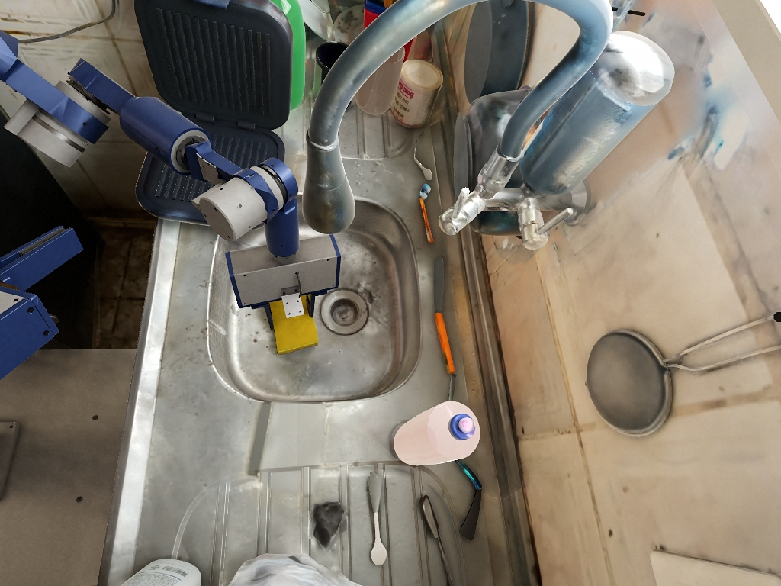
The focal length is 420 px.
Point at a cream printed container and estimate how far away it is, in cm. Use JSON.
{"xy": [429, 78], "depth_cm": 79.9}
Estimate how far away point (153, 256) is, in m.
0.645
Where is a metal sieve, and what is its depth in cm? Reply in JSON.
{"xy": [618, 377], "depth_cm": 38.8}
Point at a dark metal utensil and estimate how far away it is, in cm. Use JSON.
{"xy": [432, 517], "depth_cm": 58.1}
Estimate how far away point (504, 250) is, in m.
0.646
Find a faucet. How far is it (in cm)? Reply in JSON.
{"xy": [612, 59], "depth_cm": 30.3}
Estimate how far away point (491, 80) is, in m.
0.613
